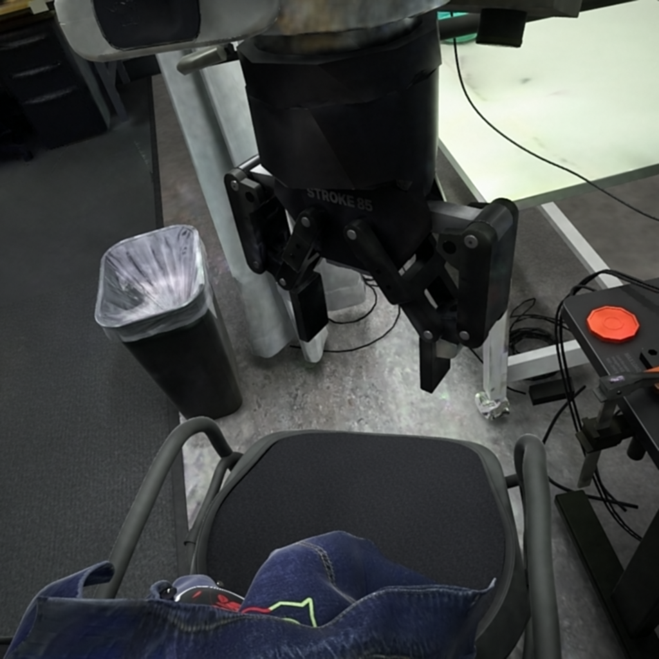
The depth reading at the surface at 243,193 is 1 foot.
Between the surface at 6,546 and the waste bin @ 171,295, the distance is 3 feet.
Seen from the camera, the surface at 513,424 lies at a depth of 5 feet.
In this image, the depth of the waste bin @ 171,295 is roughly 5 feet.
